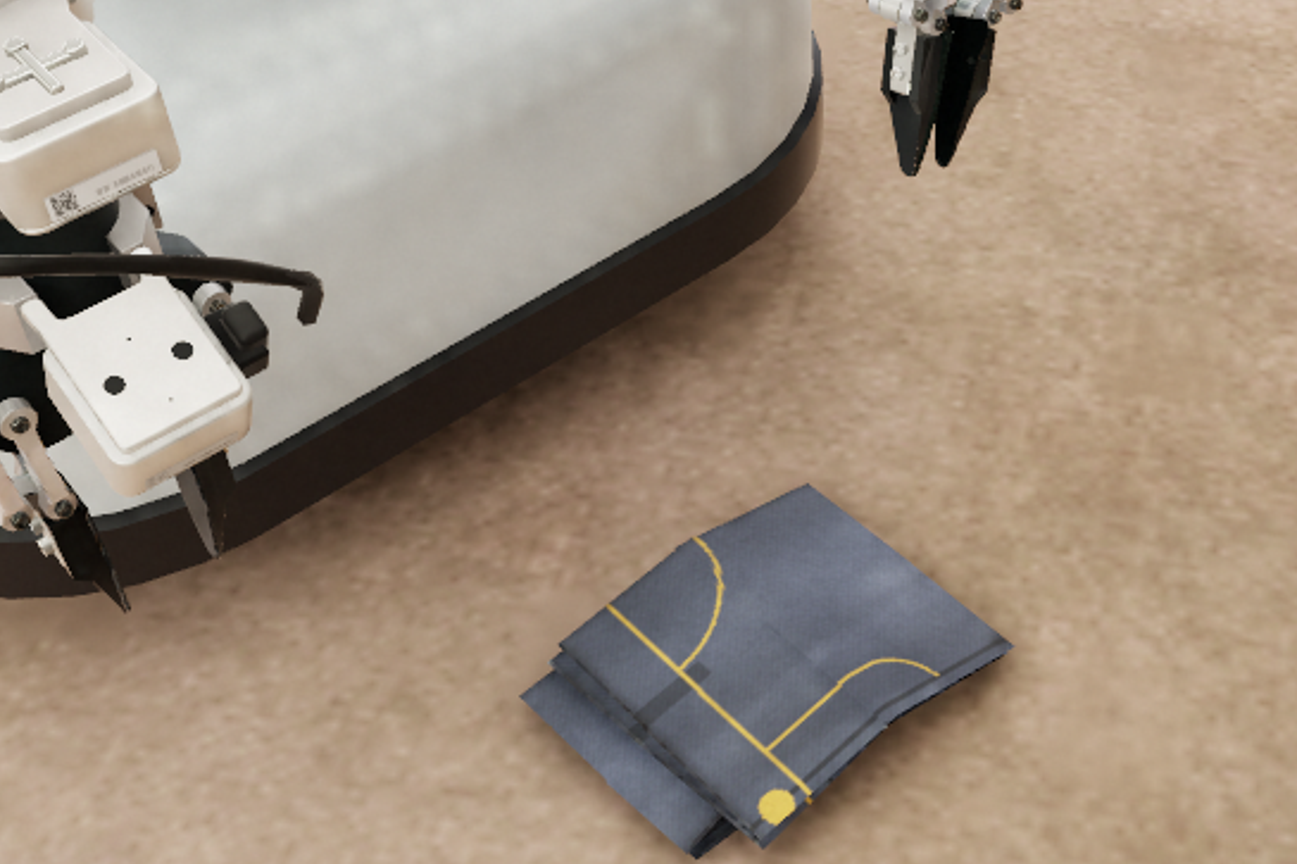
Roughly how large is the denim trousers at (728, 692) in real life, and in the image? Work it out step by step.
Physical span ≈ 18.5 cm
Edge pixels: (613, 787), (899, 552)
Span in pixels = sqrt((899 - 613)^2 + (787 - 552)^2) = 370 px
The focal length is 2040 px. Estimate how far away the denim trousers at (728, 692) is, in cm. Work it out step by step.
Depth = focal length * physical span / span in pixels = 2040 * 18.5 / 370 = 102.0 cm
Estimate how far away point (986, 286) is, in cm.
118.4
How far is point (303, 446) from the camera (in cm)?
95.4
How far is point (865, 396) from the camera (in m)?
1.122
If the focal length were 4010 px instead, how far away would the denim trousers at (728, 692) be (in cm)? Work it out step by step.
Depth = focal length * physical span / span in pixels = 4010 * 18.5 / 370 = 200.5 cm
